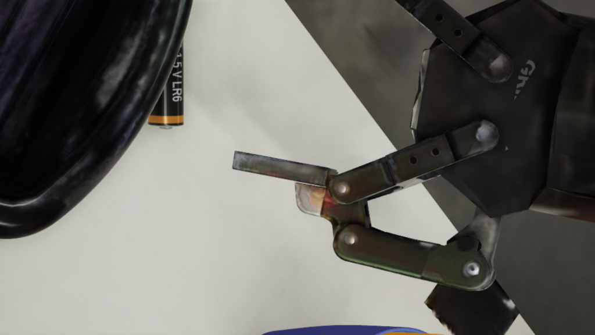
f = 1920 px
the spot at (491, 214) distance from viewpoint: 711 mm
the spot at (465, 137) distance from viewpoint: 703 mm
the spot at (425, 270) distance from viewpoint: 709 mm
